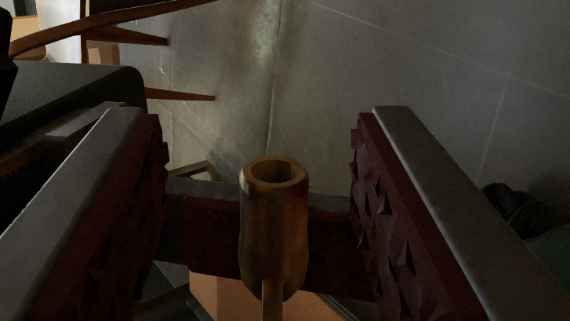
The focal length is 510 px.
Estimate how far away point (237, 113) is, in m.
1.458
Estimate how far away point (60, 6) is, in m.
1.321
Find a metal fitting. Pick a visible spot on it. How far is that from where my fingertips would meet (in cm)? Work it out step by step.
Where the fingertips would meet: pixel (258, 164), depth ≈ 7.5 cm
Metal fitting: pixel (277, 253), depth ≈ 7.0 cm
Forward = object depth - fingertip depth = 7.0 - 7.5 = -0.5 cm
Right of the fingertips ≈ 0.3 cm
Down from the fingertips ≈ 1.2 cm
Total distance = sqrt(forward^2 + right^2 + down^2) = sqrt((-0.5)^2 + 0.3^2 + 1.2^2) = 1.3 cm
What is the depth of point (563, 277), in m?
0.534
